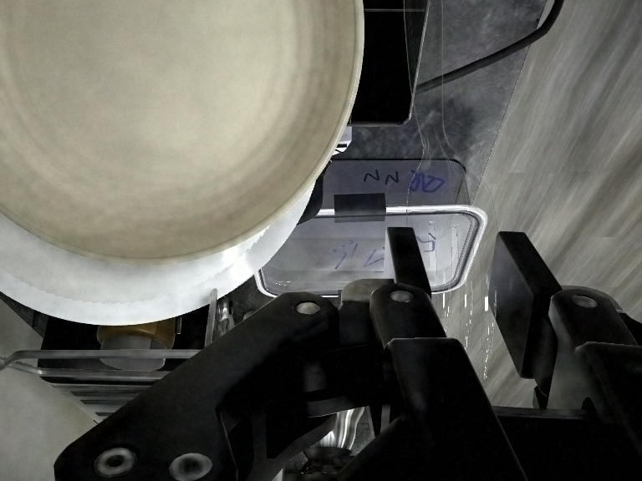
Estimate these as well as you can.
Question: How deep is the dish rack at 52,372 relative to the fingertips, in the gripper's pointing direction? Answer in a sentence.
Answer: The approach depth from the fingertips to the dish rack at 52,372 is about 4 inches.

Question: Is the dish rack at 52,372 left or right of the robot hand? Answer in a sentence.
Answer: To bring the tool in line with the dish rack at 52,372, nudge it left.

Question: need the TCP aimed at the dish rack at 52,372, camera frame up or down? Answer in a sentence.
Answer: In my own camera frame, to point at the dish rack at 52,372 I have to go down.

